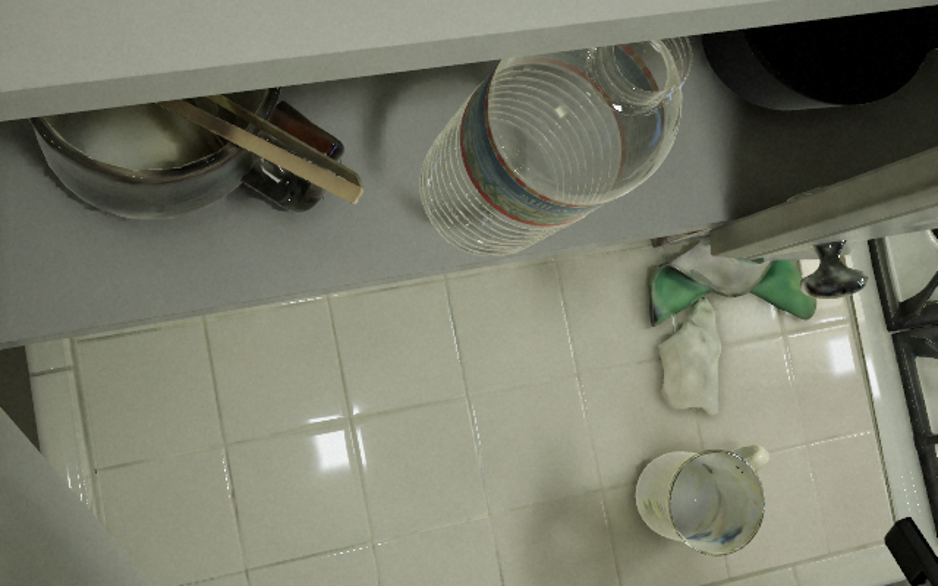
1. How far off is the crumpled white cloth at pixel (689, 365) from the cabinet door at pixel (831, 216), in centimeters?
About 56.5 centimeters.
2. need width of the crumpled white cloth at pixel (689, 365)
Use centimeters.
6.0 centimeters
3. To pick up the white mug, how wide is it across, in centimeters?
That'd be about 11.6 centimeters.
4. The length of the crumpled white cloth at pixel (689, 365) is what, in centimeters?
It's about 9.8 centimeters long.
5. Which is nearest the camera out of the crumpled white cloth at pixel (689, 365) and the cabinet door at pixel (831, 216)?
The cabinet door is closer.
